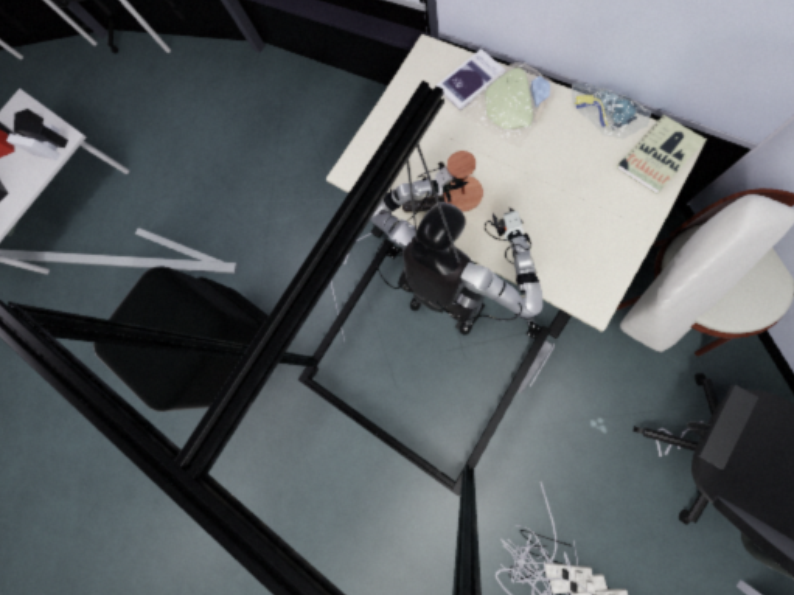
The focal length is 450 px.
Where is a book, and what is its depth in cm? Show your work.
Pixel: (457, 93)
Edge pixels: (448, 99), (490, 57)
Size in the image = √((490 - 448)² + (99 - 57)²) = 59 px
Actual size ≈ 24.9 cm
Depth = focal length × actual size / size in the image = 450 × 24.9 / 59 = 189.9 cm
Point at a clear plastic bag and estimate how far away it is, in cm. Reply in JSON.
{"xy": [634, 117], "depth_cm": 164.9}
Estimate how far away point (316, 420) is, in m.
2.404
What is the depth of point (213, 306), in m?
1.873
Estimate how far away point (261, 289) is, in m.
2.680
